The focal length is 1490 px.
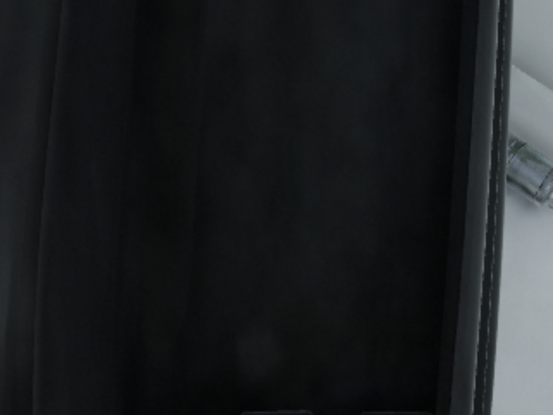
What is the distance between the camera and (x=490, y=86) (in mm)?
143

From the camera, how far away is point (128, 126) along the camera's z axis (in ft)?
0.510

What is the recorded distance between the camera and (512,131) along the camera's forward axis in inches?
30.23

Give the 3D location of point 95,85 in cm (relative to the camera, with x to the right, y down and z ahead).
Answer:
(-1.7, -1.1, 13.9)

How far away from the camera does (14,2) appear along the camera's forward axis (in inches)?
5.02

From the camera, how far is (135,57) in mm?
159

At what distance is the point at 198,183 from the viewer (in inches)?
6.52

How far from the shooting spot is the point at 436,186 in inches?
6.59

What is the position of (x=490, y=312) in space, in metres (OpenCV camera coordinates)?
(0.023, 0.011, 0.162)

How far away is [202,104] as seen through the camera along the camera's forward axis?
0.169m

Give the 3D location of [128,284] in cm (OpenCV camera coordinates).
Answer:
(-1.5, 0.8, 15.3)

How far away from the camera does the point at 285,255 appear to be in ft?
0.544
